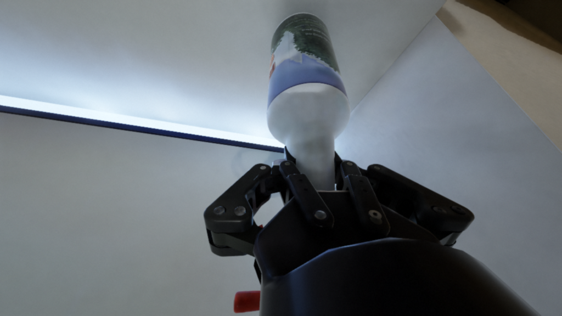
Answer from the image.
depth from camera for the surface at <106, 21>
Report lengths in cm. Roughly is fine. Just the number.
26
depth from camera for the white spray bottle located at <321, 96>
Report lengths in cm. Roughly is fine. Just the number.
14
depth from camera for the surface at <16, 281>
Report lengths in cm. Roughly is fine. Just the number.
26
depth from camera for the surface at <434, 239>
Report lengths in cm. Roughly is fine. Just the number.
7
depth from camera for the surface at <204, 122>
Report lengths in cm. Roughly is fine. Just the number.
46
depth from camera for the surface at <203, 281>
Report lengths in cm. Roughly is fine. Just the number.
32
